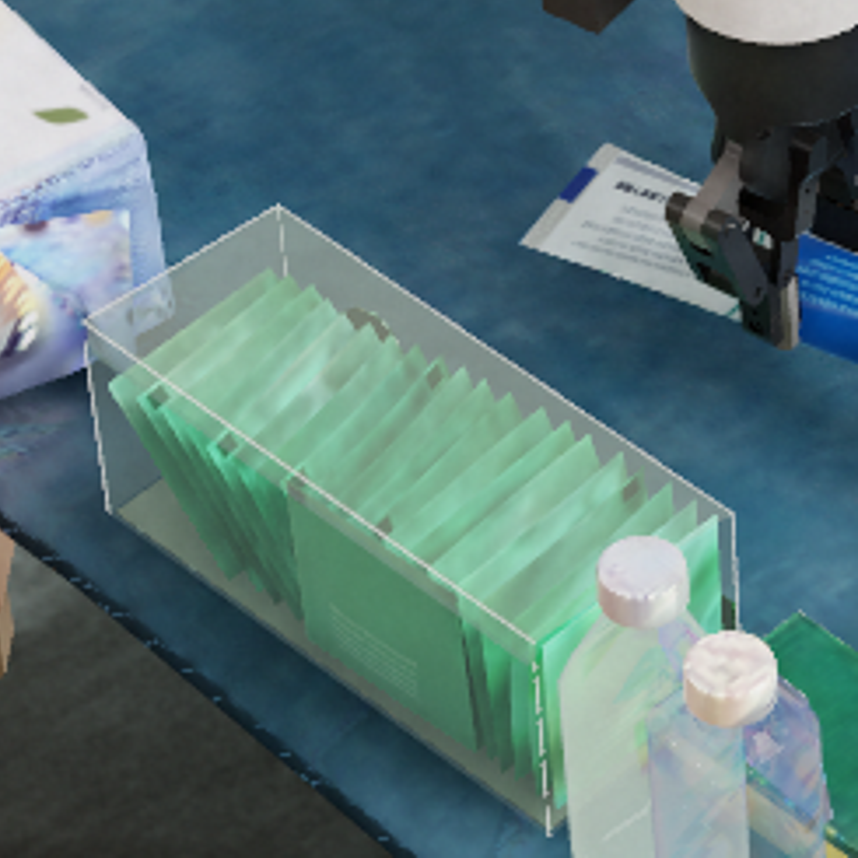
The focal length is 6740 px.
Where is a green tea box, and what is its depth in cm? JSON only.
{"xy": [355, 400], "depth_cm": 246.9}
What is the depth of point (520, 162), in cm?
269.6
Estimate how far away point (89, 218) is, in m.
2.567
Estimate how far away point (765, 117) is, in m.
2.429
